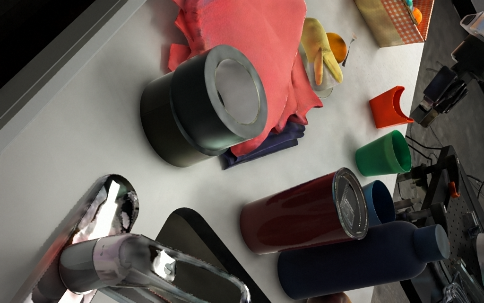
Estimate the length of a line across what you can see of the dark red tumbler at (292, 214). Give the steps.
Physical span ≈ 7.6 cm
Opposite edges: (286, 189), (301, 248)
Span in the image = √((301 - 286)² + (248 - 189)²) = 61 px
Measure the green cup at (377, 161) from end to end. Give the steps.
Physical span ≈ 10.3 cm
Opposite edges: (359, 171), (408, 147)
Span in the image = √((408 - 359)² + (171 - 147)²) = 55 px
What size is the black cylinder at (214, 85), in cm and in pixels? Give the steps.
Physical span ≈ 10.9 cm
Opposite edges: (201, 53), (237, 143)
Span in the image = √((237 - 201)² + (143 - 53)²) = 97 px
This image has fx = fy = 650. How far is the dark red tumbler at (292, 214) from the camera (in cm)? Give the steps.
Depth = focal length · physical span / span in the image = 650 · 7.6 / 61 = 81.0 cm
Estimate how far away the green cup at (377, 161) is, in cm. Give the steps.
Depth = focal length · physical span / span in the image = 650 · 10.3 / 55 = 121.7 cm
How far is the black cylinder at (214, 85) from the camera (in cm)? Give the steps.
Depth = focal length · physical span / span in the image = 650 · 10.9 / 97 = 73.0 cm
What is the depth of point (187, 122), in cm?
71.5
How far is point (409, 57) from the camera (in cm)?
157.6
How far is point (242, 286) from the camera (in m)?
0.572
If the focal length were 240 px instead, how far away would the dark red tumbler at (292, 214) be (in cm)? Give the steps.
Depth = focal length · physical span / span in the image = 240 · 7.6 / 61 = 29.9 cm
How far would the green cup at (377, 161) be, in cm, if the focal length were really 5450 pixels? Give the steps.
Depth = focal length · physical span / span in the image = 5450 · 10.3 / 55 = 1020.6 cm
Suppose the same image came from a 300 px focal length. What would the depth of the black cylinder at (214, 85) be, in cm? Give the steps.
Depth = focal length · physical span / span in the image = 300 · 10.9 / 97 = 33.7 cm
